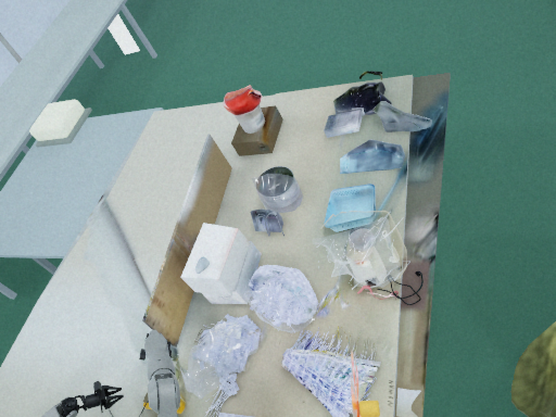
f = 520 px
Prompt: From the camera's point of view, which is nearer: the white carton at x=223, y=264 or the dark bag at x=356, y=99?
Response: The white carton

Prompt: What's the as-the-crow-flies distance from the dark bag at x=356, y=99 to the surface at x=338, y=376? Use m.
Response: 1.67 metres

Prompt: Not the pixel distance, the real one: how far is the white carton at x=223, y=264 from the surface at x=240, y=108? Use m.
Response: 1.04 metres

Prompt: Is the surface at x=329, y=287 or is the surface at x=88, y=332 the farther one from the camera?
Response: The surface at x=88, y=332

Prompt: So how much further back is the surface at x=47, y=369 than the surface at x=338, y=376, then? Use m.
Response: 0.71 metres

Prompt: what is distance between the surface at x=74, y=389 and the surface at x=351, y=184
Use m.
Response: 1.80 metres

